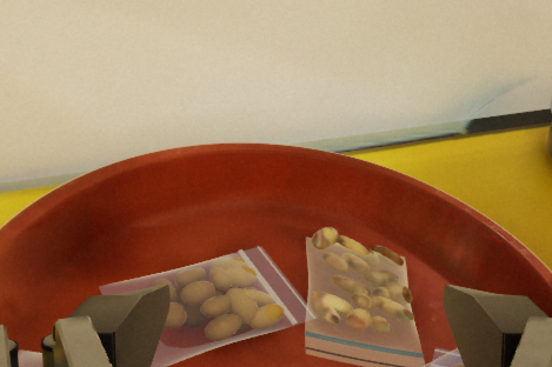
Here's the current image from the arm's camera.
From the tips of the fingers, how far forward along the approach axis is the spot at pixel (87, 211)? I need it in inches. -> Approx. 4.8 inches.
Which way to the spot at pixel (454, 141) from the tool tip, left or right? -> Right, I think.
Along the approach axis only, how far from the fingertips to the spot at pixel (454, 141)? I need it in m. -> 0.267 meters more.
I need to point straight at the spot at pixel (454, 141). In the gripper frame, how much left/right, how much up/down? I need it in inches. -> It's 3.8 inches right and 0.6 inches up in the gripper's frame.
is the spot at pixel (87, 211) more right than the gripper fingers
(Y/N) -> N
